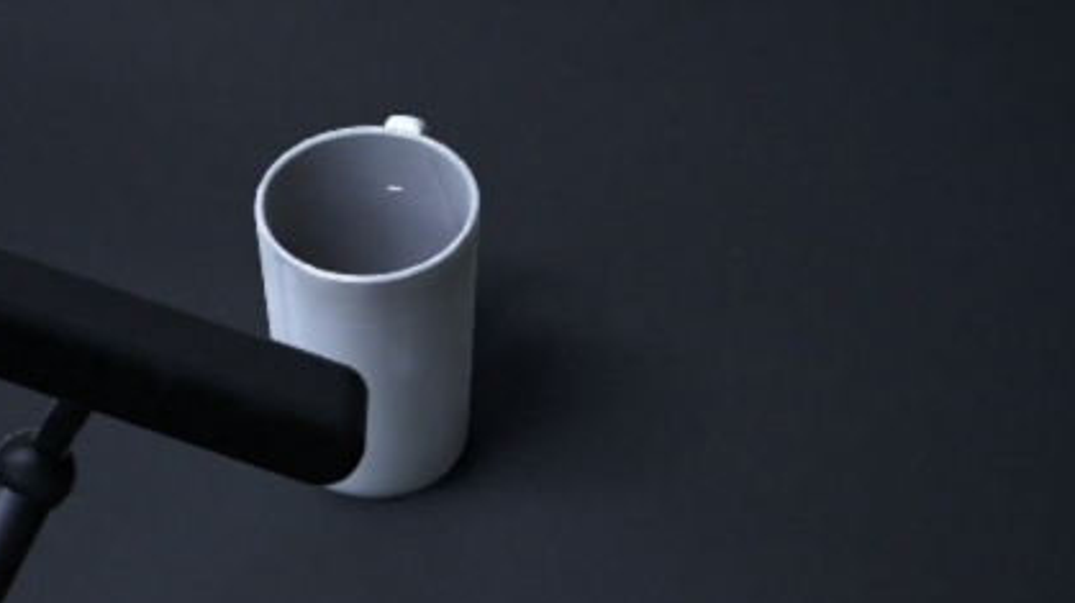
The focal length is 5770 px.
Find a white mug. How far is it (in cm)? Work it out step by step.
Position in the image: (355, 219)
Edge pixels: (356, 126), (404, 492)
Size in the image = √((404 - 356)² + (492 - 126)²) = 369 px
Actual size ≈ 14.4 cm
Depth = focal length × actual size / size in the image = 5770 × 14.4 / 369 = 225.2 cm
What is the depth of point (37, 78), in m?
2.407
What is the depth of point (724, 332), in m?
2.289
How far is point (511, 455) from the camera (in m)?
2.248
